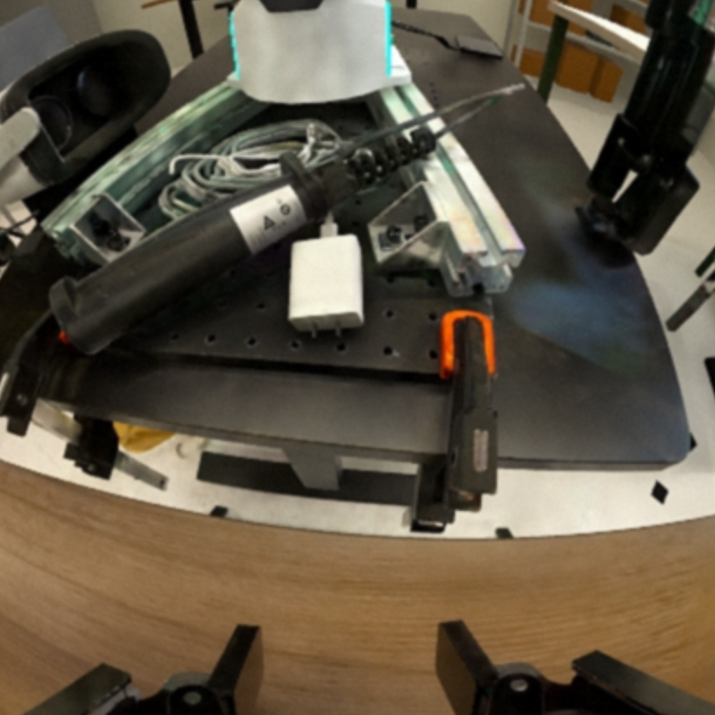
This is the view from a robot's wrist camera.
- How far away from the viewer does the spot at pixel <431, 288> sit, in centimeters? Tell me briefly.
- I'd estimate 23.3 cm.
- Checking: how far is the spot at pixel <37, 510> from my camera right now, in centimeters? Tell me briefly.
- It's roughly 17.3 cm from the lens.
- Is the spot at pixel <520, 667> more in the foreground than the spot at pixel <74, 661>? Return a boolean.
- true
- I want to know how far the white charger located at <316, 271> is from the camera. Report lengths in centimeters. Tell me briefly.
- The white charger located at <316, 271> sits about 20.2 cm away.
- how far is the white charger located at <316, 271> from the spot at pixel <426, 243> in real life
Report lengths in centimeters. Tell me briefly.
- It comes to 6.7 cm.
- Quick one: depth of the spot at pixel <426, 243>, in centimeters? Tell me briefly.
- 21.7 cm.
